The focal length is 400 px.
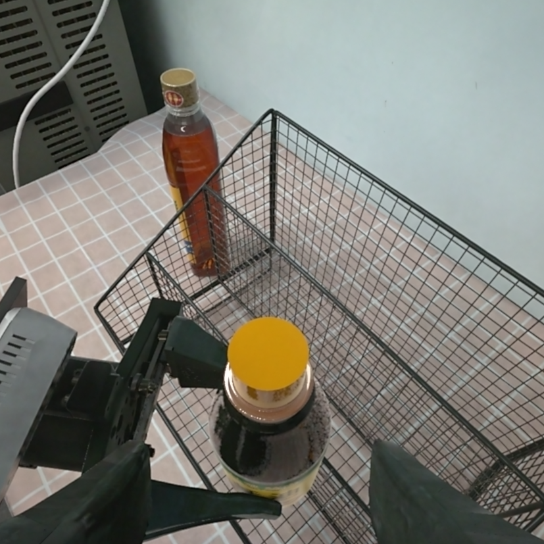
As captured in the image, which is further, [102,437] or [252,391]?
[102,437]

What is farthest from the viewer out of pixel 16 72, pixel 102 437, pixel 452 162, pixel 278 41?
pixel 16 72

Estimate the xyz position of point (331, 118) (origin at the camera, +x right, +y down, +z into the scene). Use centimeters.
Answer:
(8.9, -23.3, 62.0)

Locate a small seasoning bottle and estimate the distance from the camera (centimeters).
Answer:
(289, 438), 14.1 centimeters

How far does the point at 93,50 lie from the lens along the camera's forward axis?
75.8 centimetres

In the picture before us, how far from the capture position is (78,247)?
589 millimetres

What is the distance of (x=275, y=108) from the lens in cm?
71.1

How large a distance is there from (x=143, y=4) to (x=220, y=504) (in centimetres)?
99.9

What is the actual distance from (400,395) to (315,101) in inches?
17.61

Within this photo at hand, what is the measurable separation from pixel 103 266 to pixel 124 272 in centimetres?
20.7

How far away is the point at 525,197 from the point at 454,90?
0.143 metres

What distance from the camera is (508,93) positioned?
0.414 meters

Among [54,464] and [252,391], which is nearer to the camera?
[252,391]

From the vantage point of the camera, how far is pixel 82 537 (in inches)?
2.60

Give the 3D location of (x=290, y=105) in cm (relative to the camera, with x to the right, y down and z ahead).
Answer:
(3.0, -27.5, 67.7)

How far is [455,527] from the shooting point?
0.066 metres

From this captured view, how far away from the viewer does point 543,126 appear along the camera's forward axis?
404mm

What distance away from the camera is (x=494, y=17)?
0.391m
